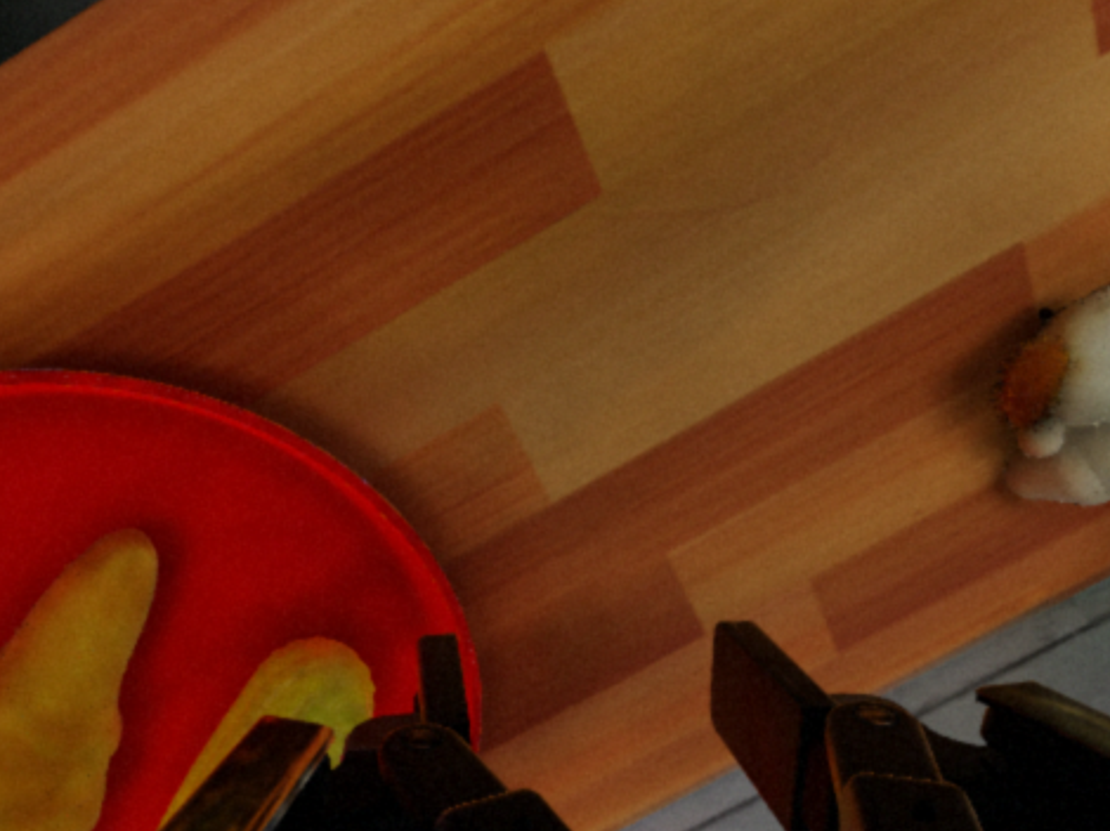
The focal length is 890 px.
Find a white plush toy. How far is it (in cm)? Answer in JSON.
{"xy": [1104, 374], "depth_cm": 18.9}
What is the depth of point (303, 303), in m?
0.189
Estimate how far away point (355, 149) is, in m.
0.177
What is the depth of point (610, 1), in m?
0.173
